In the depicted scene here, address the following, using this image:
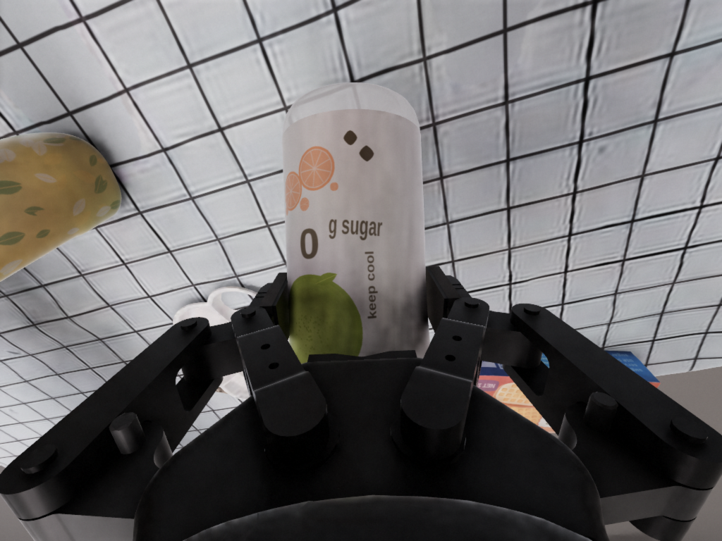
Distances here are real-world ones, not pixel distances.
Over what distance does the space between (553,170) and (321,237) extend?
0.656 feet

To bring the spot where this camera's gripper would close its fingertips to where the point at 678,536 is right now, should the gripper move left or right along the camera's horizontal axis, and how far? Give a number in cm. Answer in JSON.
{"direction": "right", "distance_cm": 6.5}

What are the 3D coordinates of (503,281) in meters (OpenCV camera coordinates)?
(0.133, 0.010, 0.284)

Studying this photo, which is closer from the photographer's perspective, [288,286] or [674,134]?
[288,286]

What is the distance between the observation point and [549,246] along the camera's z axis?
26.2 centimetres

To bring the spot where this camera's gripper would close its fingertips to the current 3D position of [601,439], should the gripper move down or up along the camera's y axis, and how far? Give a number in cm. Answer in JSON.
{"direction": "down", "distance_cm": 2.8}

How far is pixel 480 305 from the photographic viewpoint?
0.356 feet

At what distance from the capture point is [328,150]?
4.58 inches

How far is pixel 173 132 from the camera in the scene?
0.217m

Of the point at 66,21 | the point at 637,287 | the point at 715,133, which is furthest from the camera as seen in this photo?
the point at 637,287

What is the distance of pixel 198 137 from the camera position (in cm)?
21.7

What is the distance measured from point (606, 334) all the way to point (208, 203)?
0.404 metres

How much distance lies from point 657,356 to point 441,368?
407 mm

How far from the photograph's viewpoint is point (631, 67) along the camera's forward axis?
18.9 cm

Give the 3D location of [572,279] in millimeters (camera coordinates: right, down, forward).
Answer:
(195, 8, 281)

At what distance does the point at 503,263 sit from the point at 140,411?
0.891 feet

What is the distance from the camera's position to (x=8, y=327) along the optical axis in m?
0.328

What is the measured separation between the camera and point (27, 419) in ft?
1.429

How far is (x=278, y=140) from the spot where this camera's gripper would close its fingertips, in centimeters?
13.4

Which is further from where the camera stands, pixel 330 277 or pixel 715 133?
pixel 715 133

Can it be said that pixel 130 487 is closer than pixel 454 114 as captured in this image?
Yes

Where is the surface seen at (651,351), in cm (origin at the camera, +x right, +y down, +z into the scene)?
(31.3, 8.8, 33.0)

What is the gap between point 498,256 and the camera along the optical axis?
0.269 m

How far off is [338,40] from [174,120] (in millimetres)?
124

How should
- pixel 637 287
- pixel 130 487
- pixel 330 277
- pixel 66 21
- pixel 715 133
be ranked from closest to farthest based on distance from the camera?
1. pixel 130 487
2. pixel 330 277
3. pixel 66 21
4. pixel 715 133
5. pixel 637 287

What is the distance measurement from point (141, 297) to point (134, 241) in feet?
0.210

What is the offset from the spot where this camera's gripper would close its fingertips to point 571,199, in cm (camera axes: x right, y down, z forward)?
(16.4, -6.4, 8.5)
